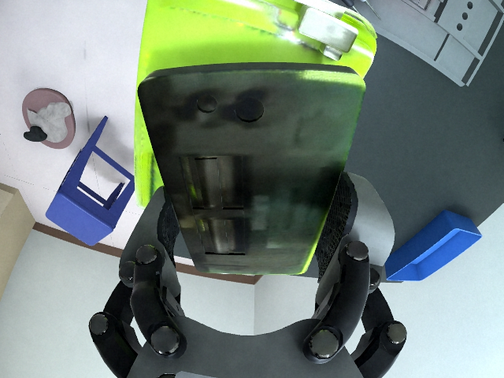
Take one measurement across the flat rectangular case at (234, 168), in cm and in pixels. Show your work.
Physical size ≈ 7.8 cm
Endpoints: (159, 168), (344, 168)
Size in the image = 344 − 159 = 185 px
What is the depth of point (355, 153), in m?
0.275
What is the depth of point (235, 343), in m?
0.061
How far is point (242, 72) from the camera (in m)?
0.073
